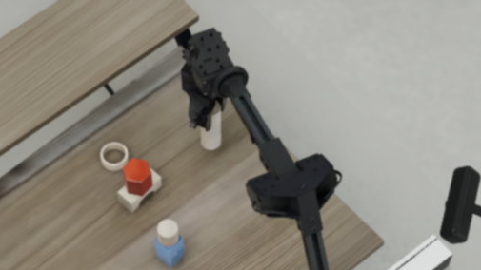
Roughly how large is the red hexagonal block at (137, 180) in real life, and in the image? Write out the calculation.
Actual size ≈ 5.4 cm
Edge pixels: (135, 158), (139, 195)
Apparent size = sqrt((139 - 135)^2 + (195 - 158)^2) = 37 px
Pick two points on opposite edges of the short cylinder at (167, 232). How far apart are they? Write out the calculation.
Actual size ≈ 4.0 cm
Edge pixels: (167, 218), (167, 246)
Apparent size = 246 - 218 = 28 px
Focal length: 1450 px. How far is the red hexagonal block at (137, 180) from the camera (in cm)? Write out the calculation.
Depth = focal length * actual size / apparent size = 1450 * 5.4 / 37 = 211.6 cm
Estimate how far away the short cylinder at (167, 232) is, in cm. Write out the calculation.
Depth = focal length * actual size / apparent size = 1450 * 4.0 / 28 = 207.1 cm
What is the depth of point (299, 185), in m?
1.720
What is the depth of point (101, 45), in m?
2.073
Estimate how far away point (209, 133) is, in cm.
207.1
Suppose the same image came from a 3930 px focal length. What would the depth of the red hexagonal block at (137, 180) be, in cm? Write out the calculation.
Depth = focal length * actual size / apparent size = 3930 * 5.4 / 37 = 573.6 cm
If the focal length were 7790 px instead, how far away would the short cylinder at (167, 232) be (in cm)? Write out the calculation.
Depth = focal length * actual size / apparent size = 7790 * 4.0 / 28 = 1112.9 cm
